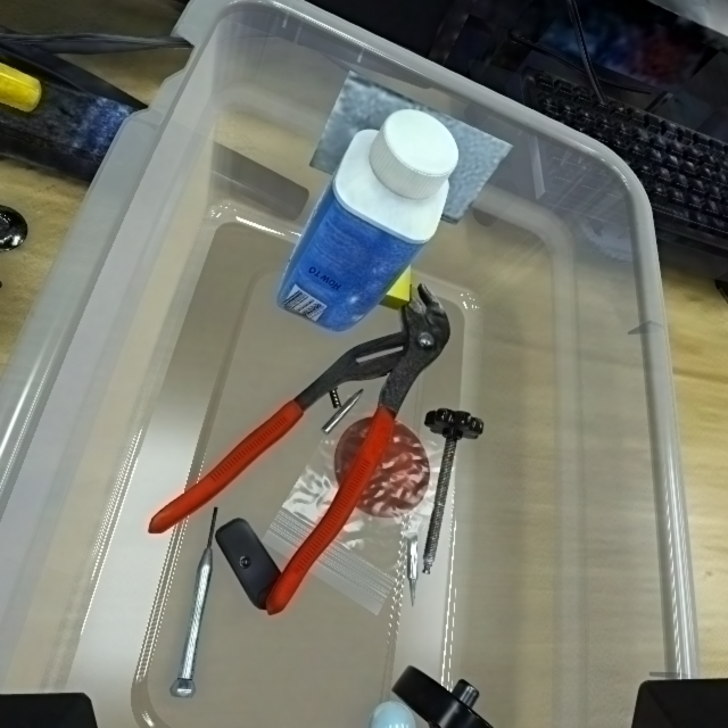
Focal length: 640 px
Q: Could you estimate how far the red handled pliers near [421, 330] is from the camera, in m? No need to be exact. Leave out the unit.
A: 0.43
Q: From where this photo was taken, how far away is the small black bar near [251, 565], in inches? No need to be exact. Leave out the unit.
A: 13
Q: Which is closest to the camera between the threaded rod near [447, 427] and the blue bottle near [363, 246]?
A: blue bottle
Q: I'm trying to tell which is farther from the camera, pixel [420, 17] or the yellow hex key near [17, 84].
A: pixel [420, 17]
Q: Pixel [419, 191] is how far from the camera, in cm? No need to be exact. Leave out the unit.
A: 30
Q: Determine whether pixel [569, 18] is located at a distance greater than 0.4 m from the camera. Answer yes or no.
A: yes
